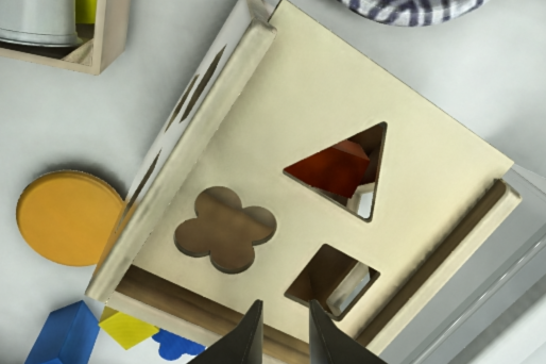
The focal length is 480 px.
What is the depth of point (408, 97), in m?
0.20
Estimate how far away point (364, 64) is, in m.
0.19
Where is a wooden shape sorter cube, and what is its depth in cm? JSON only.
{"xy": [221, 248], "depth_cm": 28.8}
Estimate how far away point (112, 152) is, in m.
0.33
